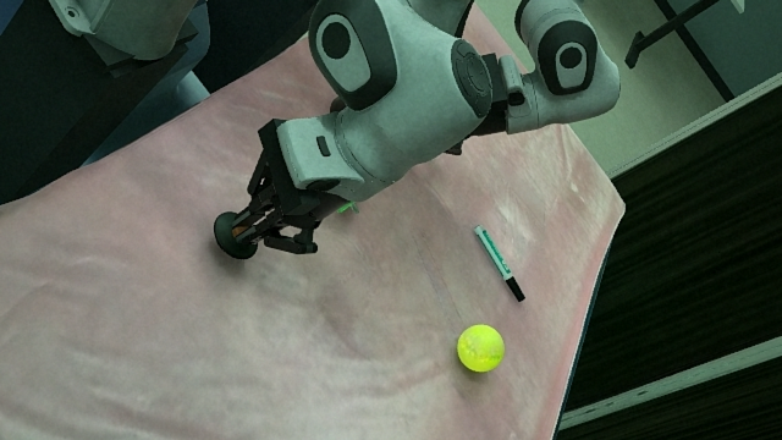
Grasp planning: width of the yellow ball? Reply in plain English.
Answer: The span of the yellow ball from edge to edge is 6.5 cm.
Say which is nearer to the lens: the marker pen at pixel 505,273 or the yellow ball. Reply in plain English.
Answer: Of the marker pen at pixel 505,273 and the yellow ball, the camera is closer to the yellow ball.
